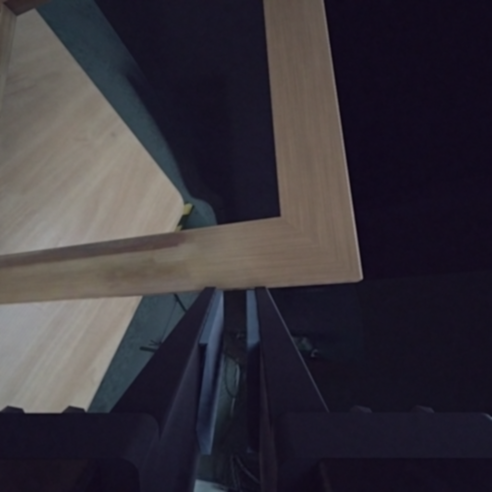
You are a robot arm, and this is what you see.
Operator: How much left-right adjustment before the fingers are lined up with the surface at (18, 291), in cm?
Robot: 11 centimeters to the left.
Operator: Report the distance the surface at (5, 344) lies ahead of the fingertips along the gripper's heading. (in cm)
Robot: About 12 centimeters along the axis.
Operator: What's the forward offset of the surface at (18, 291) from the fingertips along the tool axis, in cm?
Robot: The surface at (18, 291) is 3 centimeters ahead.
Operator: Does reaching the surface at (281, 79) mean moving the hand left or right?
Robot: It's right for the surface at (281, 79).
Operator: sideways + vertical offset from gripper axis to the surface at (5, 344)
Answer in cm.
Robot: Move the gripper 21 centimeters to the left and 7 centimeters down.
